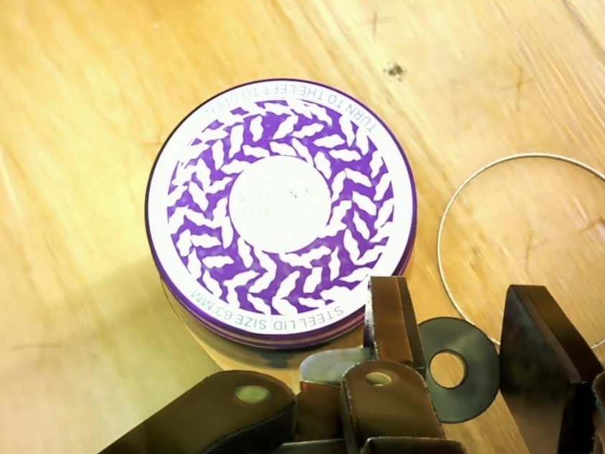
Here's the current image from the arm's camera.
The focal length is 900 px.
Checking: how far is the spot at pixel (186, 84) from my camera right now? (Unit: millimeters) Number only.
364
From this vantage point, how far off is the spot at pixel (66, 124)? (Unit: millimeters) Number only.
360
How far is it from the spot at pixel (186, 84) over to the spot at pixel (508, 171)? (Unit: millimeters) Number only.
133
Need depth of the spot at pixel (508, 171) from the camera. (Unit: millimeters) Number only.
352
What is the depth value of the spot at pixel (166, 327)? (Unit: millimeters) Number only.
338
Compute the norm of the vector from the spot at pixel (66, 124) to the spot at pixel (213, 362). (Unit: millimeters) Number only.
114
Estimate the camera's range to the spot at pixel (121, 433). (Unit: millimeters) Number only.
328
